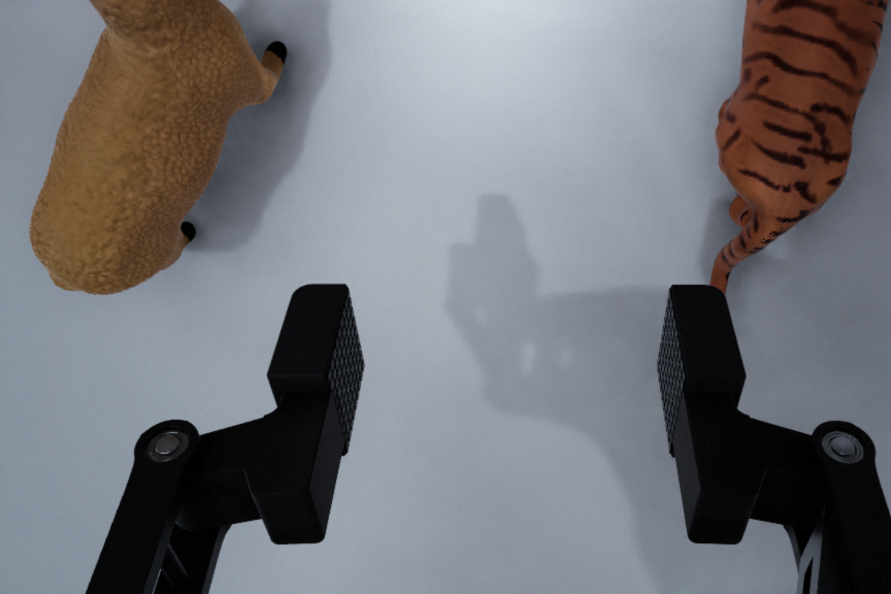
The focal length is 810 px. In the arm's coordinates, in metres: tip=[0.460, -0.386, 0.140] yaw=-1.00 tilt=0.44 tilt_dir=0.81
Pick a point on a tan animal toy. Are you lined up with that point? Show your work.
Tan animal toy: at (119, 155)
Spot straight below the gripper: (552, 219)
Offset right in the image ≈ -0.075 m
Offset up in the image ≈ 0.023 m
Image right, in the arm's axes = (cos(yaw), sin(yaw)) = (cos(-1.00), sin(-1.00)) = (0.540, -0.841)
Image up, in the arm's axes = (-sin(yaw), cos(yaw)) = (0.841, 0.540)
Move = offset right · image right + offset up · image up = -0.075 · (0.540, -0.841) + 0.023 · (0.841, 0.540) = (-0.021, 0.075) m
Target = tip + move = (0.460, -0.386) + (-0.021, 0.075) = (0.439, -0.311) m
Distance to move = √((-0.021)² + 0.075²) = 0.078 m
Lined up (within 0.02 m)? 0.078 ≥ 0.02, so no
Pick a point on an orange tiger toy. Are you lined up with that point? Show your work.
Orange tiger toy: at (770, 167)
Spot straight below the gripper: (552, 219)
Offset right in the image ≈ 0.042 m
Offset up in the image ≈ 0.023 m
Image right, in the arm's axes = (cos(yaw), sin(yaw)) = (cos(-1.00), sin(-1.00)) = (0.540, -0.841)
Image up, in the arm's axes = (-sin(yaw), cos(yaw)) = (0.841, 0.540)
Move = offset right · image right + offset up · image up = 0.042 · (0.540, -0.841) + 0.023 · (0.841, 0.540) = (0.042, -0.023) m
Target = tip + move = (0.460, -0.386) + (0.042, -0.023) = (0.502, -0.409) m
Distance to move = √(0.042² + (-0.023)²) = 0.048 m
Lined up (within 0.02 m)? 0.048 ≥ 0.02, so no
